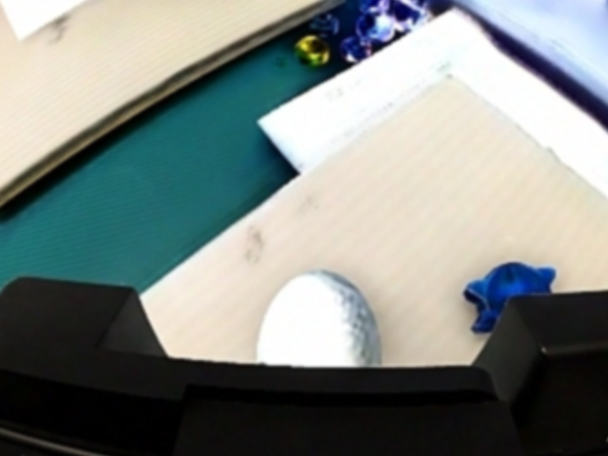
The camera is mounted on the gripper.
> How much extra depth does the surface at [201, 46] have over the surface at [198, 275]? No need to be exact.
0.07 metres
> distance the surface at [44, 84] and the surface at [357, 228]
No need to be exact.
0.23 metres
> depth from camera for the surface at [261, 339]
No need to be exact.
0.16 metres
